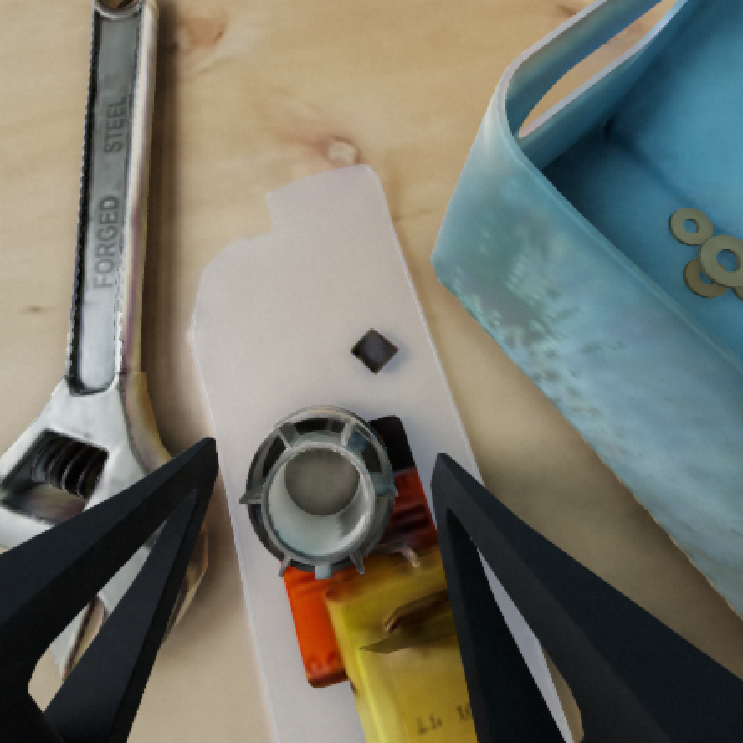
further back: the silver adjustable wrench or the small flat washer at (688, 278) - the small flat washer
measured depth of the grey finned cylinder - 12 cm
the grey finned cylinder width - 5 cm
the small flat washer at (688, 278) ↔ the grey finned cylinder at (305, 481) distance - 17 cm
